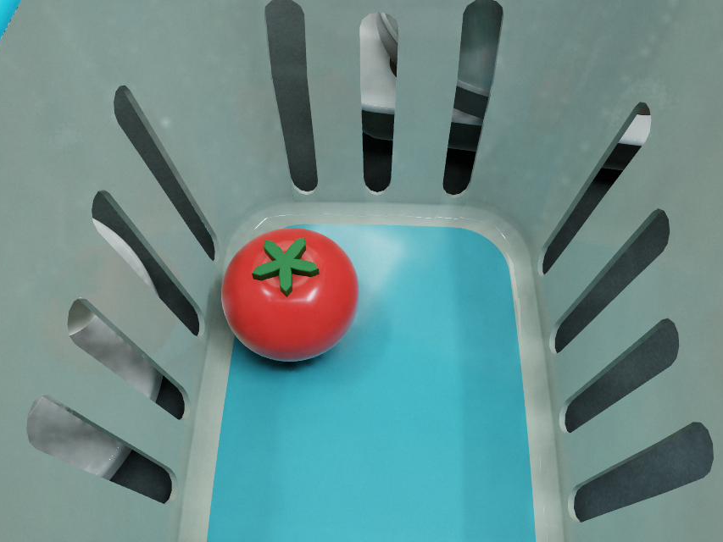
> How far into the scene is the toy tomato seen at [269, 284], counting from the camera in cm?
Approx. 22.2 cm.
> Estimate how far from the lens the point at [302, 212] is. I need it in cm.
Approx. 28.2 cm.
> Work out how far the point at [332, 327] is from the camera's viewpoint. I need it in cm.
Approx. 22.6 cm.
> Estimate the extra distance from the camera to the point at [201, 320] compared with the point at [112, 178]. I need it in cm.
Approx. 5.2 cm.
> Depth estimate for the point at [155, 93], please. I need it in cm.
Approx. 21.9 cm.
> How far does the point at [580, 246] lie from the point of view of this shot in cm?
Approx. 22.7 cm.
> Estimate the real-world distance between the point at [302, 212] and the toy tomato seen at [269, 284]. I need it in cm.
Approx. 6.6 cm.
> the camera and the point at [608, 138] less than 10 cm apart? Yes or no?
No.
